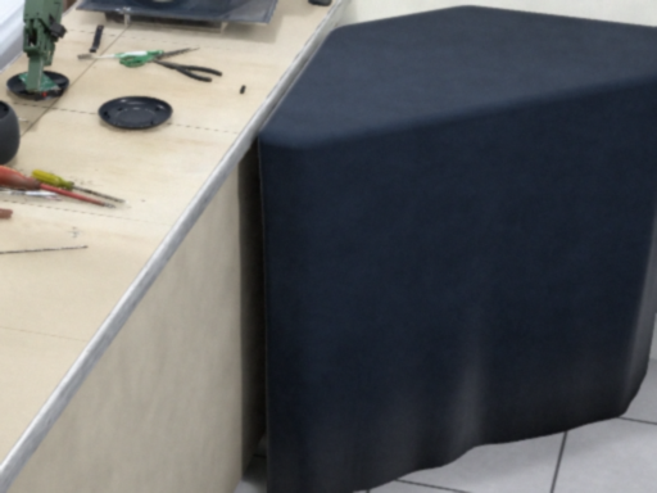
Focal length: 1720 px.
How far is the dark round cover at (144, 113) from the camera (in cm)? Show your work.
Real size: about 14.9 cm
Opposite edges: (97, 113), (171, 113)
Apparent size = 171 - 97 = 74 px
Distance from the camera = focal length * real size / apparent size = 1720 * 14.9 / 74 = 346.3 cm
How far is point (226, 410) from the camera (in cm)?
372.1
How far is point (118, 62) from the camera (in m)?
3.713
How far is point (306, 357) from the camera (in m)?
3.667
